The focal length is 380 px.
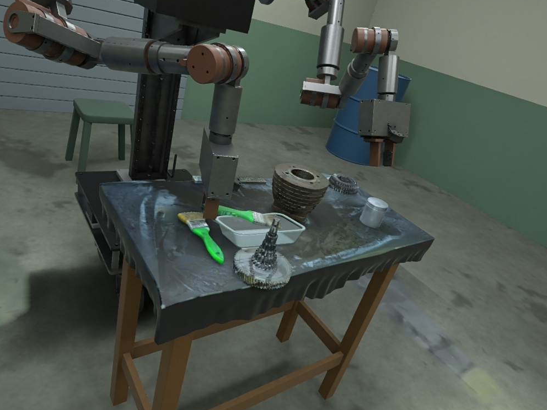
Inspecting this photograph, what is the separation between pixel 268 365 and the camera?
140.3 centimetres

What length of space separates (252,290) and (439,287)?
71.75 inches

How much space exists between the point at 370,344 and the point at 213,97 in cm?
135.1

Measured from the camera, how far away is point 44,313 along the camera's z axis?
1.346m

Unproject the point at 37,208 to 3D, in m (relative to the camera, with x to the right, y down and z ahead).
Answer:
(-1.154, 0.015, 1.865)

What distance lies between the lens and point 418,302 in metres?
1.998

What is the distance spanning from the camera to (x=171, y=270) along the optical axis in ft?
2.151

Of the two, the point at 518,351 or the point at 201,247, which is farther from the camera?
the point at 518,351

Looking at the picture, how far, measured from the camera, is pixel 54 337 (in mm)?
1276

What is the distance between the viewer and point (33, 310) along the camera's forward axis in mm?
1347

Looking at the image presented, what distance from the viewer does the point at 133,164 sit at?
143.8 cm

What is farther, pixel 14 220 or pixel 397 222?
pixel 14 220

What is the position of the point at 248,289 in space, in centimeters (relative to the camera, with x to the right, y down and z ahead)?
(-4.3, 14.9, 67.5)

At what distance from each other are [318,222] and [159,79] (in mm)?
801

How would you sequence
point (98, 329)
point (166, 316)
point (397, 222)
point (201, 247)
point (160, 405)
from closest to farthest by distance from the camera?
point (166, 316), point (201, 247), point (160, 405), point (397, 222), point (98, 329)

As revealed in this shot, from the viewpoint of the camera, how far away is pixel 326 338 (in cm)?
131.9

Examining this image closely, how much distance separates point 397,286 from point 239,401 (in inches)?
52.07
